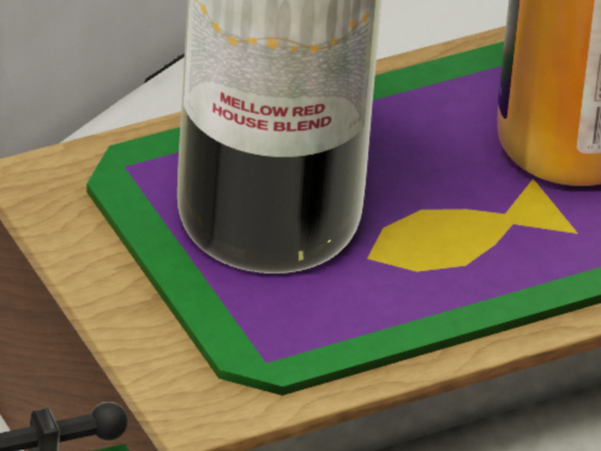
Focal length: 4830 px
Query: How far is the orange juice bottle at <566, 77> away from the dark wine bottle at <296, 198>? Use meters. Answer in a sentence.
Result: The distance from the orange juice bottle at <566, 77> to the dark wine bottle at <296, 198> is 0.10 m.
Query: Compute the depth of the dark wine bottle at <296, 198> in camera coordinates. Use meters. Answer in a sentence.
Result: From where the picture was taken, the dark wine bottle at <296, 198> is about 1.54 m away.
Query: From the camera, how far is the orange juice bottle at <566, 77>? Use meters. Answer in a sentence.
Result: The distance from the camera to the orange juice bottle at <566, 77> comes out to 1.57 m.
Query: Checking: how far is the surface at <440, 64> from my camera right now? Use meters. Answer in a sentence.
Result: From the viewpoint of this photo, the surface at <440, 64> is 1.65 m away.
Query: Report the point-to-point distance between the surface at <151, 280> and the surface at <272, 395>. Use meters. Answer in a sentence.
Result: The surface at <151, 280> and the surface at <272, 395> are 0.06 m apart.
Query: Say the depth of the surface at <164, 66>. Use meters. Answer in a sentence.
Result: Measured from the camera, the surface at <164, 66> is 1.81 m away.
